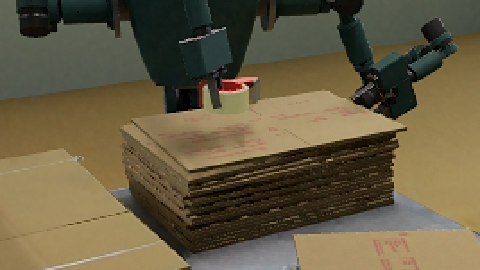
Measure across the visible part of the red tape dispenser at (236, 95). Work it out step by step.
Real size ~ 13.4 cm
Opposite edges: (198, 95), (259, 95)
Size in pixels = 259 - 198 = 61 px
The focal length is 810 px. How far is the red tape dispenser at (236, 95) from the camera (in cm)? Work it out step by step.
Depth = focal length * real size / size in pixels = 810 * 13.4 / 61 = 177.9 cm
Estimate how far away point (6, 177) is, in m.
1.75
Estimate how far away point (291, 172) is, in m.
1.76
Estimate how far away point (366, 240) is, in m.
1.63
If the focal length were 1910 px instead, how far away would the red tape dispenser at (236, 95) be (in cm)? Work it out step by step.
Depth = focal length * real size / size in pixels = 1910 * 13.4 / 61 = 419.6 cm
